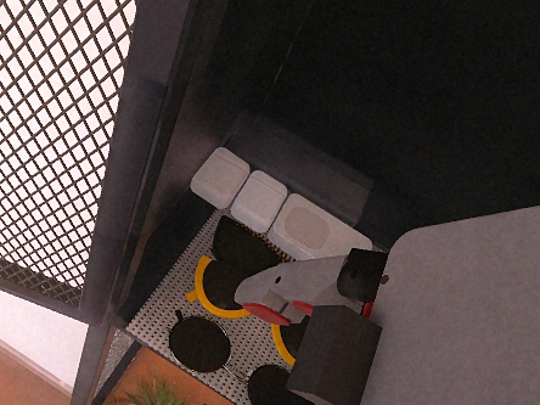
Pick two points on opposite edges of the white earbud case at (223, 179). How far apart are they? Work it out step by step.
Real size ≈ 4.4 cm
Opposite edges: (202, 165), (238, 189)
Size in the image = sqrt((238 - 202)^2 + (189 - 165)^2) = 43 px
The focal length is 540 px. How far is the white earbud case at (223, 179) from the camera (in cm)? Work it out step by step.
Depth = focal length * real size / size in the image = 540 * 4.4 / 43 = 55.3 cm
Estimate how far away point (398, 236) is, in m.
0.539
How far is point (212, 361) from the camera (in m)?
0.411
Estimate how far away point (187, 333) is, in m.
0.422
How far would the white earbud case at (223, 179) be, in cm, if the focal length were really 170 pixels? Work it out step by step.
Depth = focal length * real size / size in the image = 170 * 4.4 / 43 = 17.4 cm
